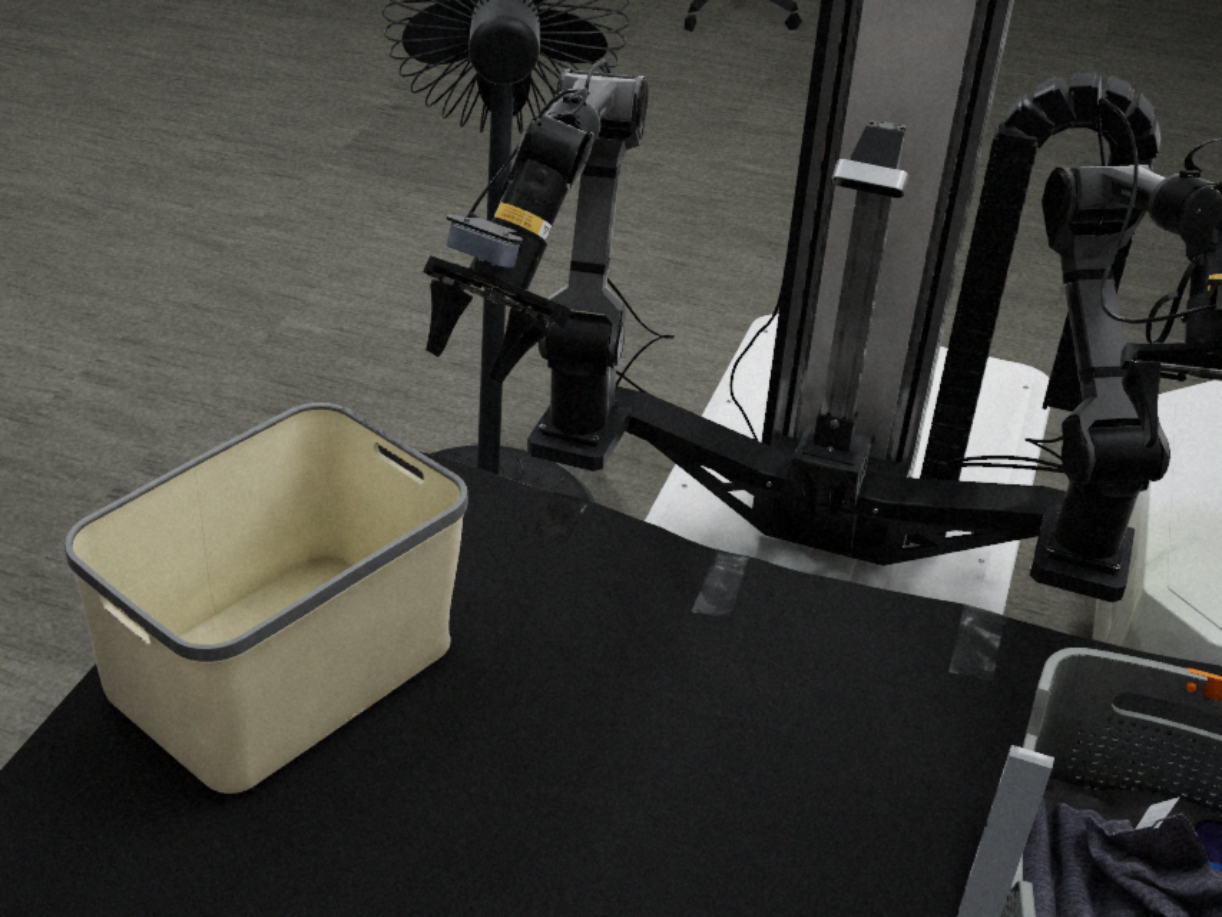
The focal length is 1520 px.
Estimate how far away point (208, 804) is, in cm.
143.8
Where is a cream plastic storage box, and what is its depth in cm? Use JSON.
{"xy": [255, 629], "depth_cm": 133.1}
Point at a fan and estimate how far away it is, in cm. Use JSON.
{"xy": [479, 35], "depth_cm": 233.3}
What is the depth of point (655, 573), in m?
1.732
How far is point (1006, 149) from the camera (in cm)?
167.9
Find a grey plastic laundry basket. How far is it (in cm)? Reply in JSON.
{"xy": [1062, 697], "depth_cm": 138.4}
